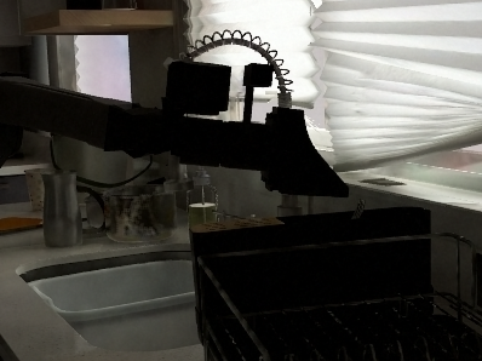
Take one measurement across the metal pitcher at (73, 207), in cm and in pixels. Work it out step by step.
Physical span ≈ 16.6 cm
Opposite edges: (71, 169), (75, 245)
Apparent span = sqrt((75 - 71)^2 + (245 - 169)^2) = 76 px
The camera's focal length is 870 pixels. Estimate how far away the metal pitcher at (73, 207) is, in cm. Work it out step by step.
Depth = focal length * physical span / apparent span = 870 * 16.6 / 76 = 190.0 cm
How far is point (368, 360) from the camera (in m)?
0.97
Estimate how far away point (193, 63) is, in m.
1.01
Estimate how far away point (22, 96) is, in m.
1.10
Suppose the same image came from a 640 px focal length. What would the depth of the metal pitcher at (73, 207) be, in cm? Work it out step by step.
Depth = focal length * physical span / apparent span = 640 * 16.6 / 76 = 139.8 cm
